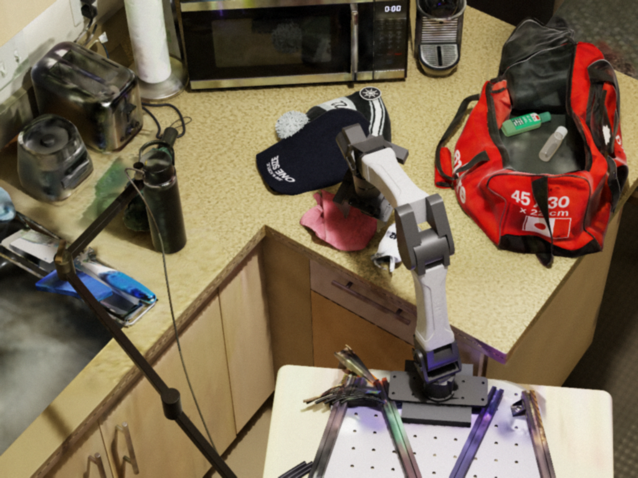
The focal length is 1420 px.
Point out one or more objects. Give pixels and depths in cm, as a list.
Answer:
- dish brush (113, 276): 295.4 cm
- white paper towel roll (142, 16): 317.4 cm
- silver toaster (63, 84): 313.6 cm
- black power cord (159, 138): 324.6 cm
- red bag (573, 94): 306.8 cm

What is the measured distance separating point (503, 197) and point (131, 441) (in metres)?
0.939

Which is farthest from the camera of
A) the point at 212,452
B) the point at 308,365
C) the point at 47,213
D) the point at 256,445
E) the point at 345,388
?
the point at 256,445

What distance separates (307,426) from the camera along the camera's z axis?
288.3cm

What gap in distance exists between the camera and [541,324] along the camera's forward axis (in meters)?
3.293

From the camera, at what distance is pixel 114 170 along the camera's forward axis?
10.481 feet

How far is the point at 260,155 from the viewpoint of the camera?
319.8 centimetres

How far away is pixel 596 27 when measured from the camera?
12.247ft

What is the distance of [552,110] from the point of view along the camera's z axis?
3.266 meters

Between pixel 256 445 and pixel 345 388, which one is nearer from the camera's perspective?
pixel 345 388

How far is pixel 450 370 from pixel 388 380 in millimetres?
164

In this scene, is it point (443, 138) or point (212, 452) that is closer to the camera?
point (212, 452)

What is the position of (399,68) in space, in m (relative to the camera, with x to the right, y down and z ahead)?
(0.188, -0.396, 3.303)

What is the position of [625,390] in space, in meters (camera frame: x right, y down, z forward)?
(0.822, 0.407, 3.814)

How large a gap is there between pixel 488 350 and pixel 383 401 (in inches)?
9.43

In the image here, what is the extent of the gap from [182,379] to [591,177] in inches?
39.61

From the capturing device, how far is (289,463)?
2.830m

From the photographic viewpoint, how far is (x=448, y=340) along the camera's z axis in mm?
2772
